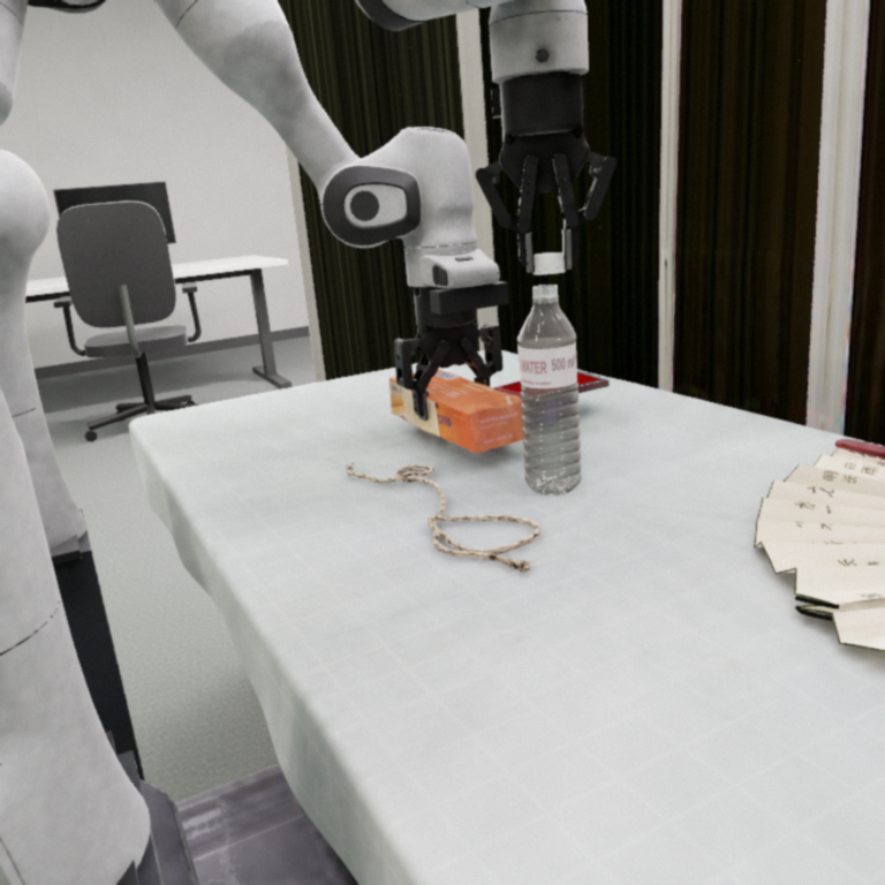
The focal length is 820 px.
Operator: What's the camera depth reading for the clear plastic water bottle located at 550,473? Tell me briefly.
Robot: Its depth is about 32.9 inches.
Operator: For my lab report, what is the width of the clear plastic water bottle located at 550,473? Tell me briefly.
Robot: Somewhere near 2.2 inches.
Operator: Can you estimate how far the curled beige rope located at 431,522 is from the clear plastic water bottle located at 550,473? Tell me briefly.
Robot: Around 5.5 inches, point to point.
